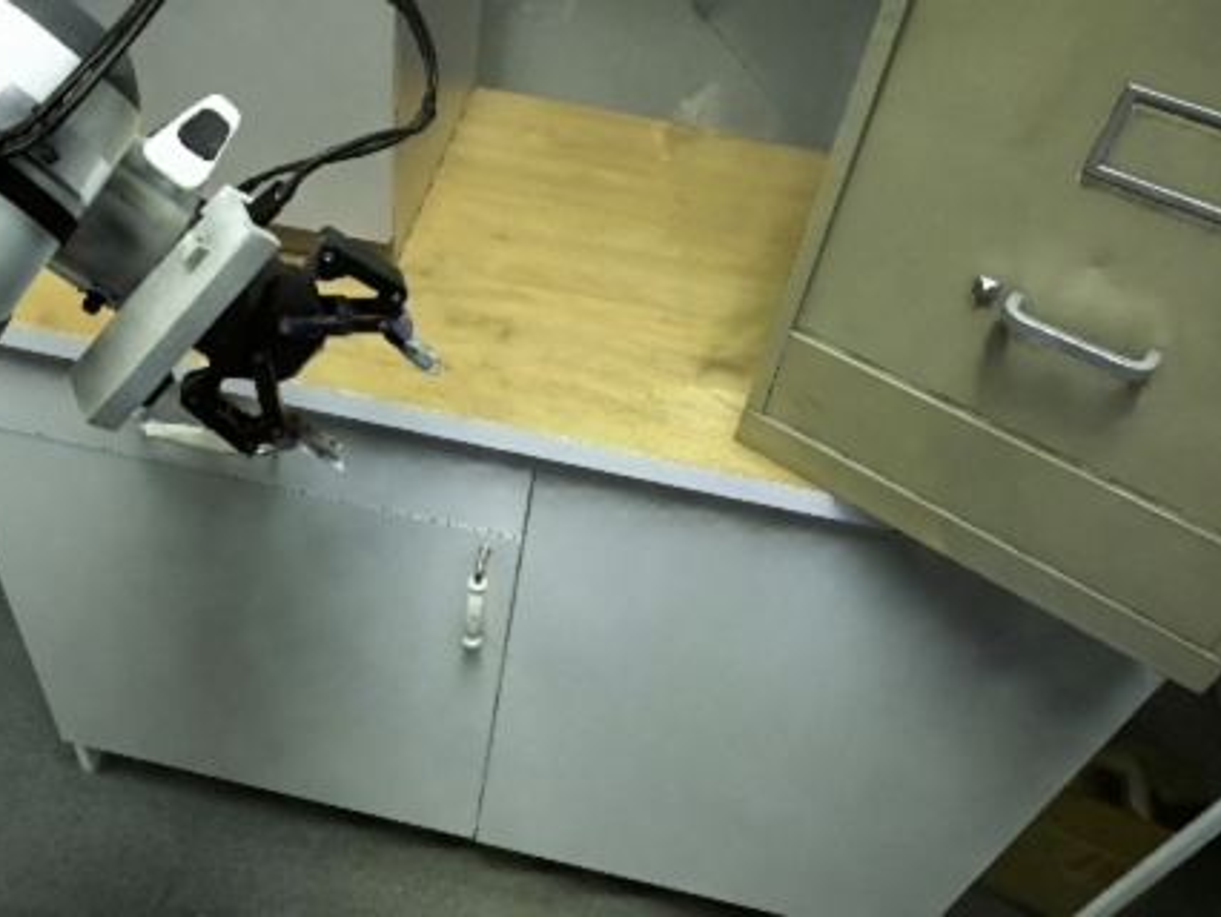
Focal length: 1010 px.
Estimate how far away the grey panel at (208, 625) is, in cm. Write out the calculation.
Actual size ≈ 60.7 cm
Opposite edges: (0, 582), (498, 686)
Size in pixels = √((498 − 0)² + (686 − 582)²) = 509 px
Depth = focal length × actual size ÷ size in pixels = 1010 × 60.7 ÷ 509 = 120.4 cm
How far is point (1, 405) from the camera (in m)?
0.990
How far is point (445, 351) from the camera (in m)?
0.917
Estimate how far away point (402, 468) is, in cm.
94.0
